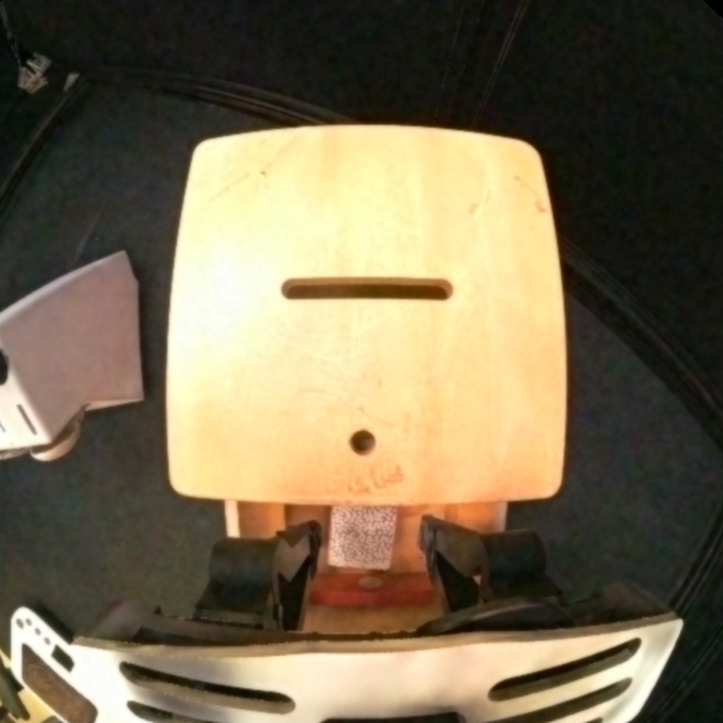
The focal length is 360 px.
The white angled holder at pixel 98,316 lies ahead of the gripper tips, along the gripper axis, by 0.014m.
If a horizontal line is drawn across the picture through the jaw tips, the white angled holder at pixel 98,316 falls above it.
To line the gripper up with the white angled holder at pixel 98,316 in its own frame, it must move 0.113m up.
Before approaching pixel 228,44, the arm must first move 0.100m to the left and 0.325m up.
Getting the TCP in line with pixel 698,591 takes 0.338m to the right and 0.132m down.
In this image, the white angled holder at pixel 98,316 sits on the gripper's left.
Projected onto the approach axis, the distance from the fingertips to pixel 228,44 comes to 0.007m.
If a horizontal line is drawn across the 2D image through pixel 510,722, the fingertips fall above it.
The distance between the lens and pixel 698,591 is 0.205m.
